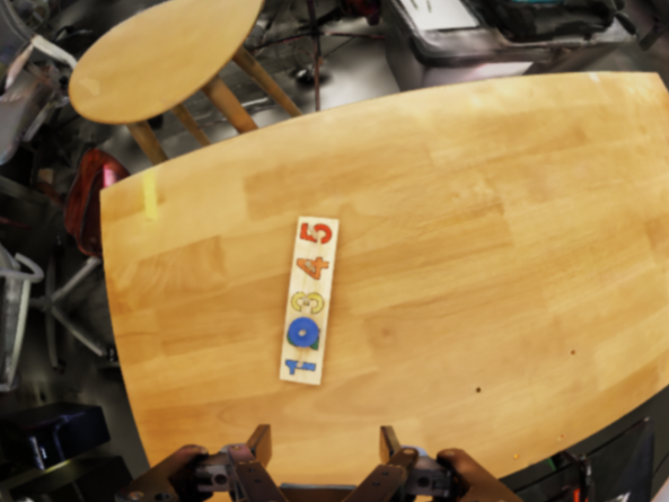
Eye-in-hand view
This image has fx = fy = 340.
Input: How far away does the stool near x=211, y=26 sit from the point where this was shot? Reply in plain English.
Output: Roughly 49 centimetres.
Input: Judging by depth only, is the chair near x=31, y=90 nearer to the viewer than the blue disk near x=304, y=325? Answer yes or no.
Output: no
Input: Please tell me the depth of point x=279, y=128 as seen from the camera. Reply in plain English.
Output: Estimated at 48 centimetres.
